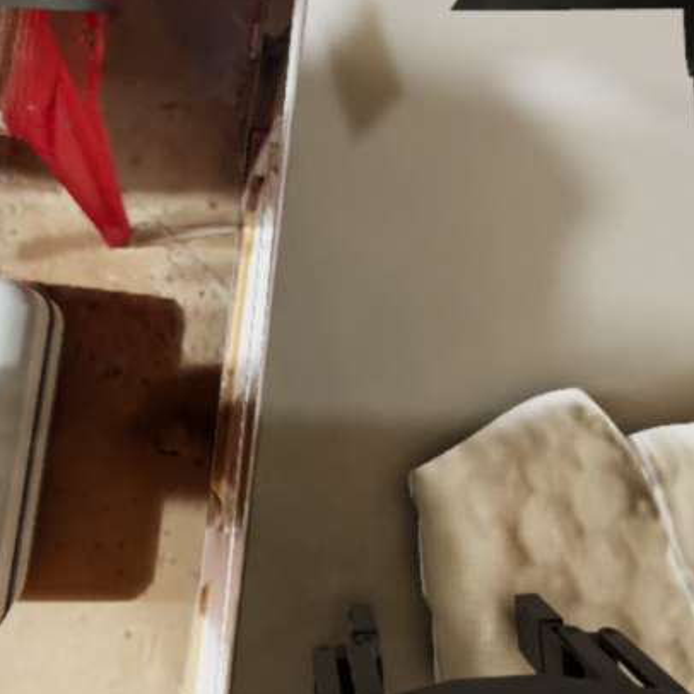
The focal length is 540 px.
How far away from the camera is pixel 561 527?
0.213 meters

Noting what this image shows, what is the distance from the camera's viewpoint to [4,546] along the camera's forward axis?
2.336ft

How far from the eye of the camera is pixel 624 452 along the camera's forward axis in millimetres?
220

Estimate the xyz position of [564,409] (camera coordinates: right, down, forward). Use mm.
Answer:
(84, 23, 218)

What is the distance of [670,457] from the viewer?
0.756 ft

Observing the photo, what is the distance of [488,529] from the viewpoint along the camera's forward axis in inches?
8.01

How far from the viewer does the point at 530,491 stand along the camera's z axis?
0.211 metres

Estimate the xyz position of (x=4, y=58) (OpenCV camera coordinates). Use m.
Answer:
(-0.197, -0.166, 0.292)

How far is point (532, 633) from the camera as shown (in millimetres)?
181

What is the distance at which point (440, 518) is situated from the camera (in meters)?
0.201

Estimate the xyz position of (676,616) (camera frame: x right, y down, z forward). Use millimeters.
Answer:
(119, 97, 211)

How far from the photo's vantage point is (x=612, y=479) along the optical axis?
21.8cm
